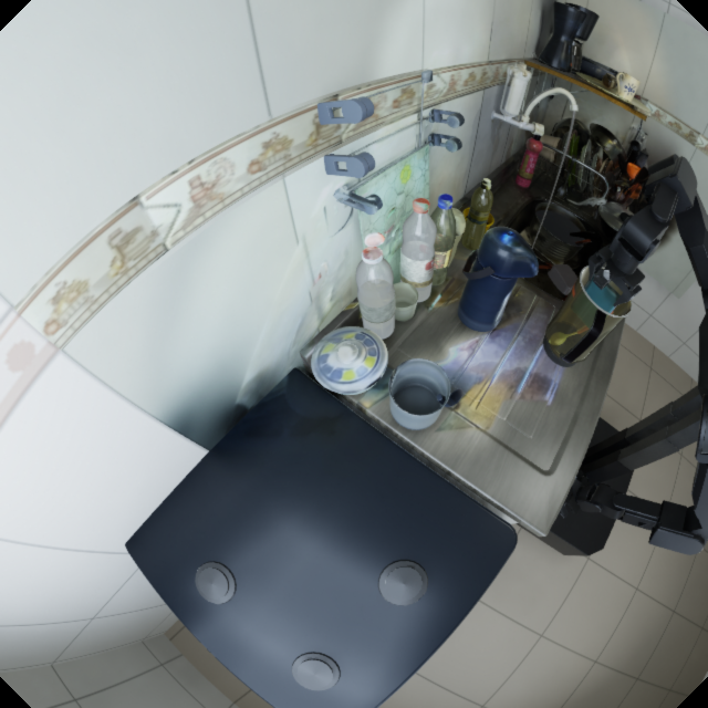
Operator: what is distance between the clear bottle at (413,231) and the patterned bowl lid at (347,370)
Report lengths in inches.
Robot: 12.4
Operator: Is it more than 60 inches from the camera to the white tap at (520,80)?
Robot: nope
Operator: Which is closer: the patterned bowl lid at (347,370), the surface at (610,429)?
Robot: patterned bowl lid at (347,370)
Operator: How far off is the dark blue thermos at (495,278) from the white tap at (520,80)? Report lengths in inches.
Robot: 25.4
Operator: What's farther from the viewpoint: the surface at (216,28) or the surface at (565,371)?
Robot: surface at (565,371)
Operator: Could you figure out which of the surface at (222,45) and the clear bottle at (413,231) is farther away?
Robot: clear bottle at (413,231)
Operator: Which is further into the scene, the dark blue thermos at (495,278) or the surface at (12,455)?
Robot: dark blue thermos at (495,278)
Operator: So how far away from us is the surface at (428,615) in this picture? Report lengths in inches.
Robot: 17.9
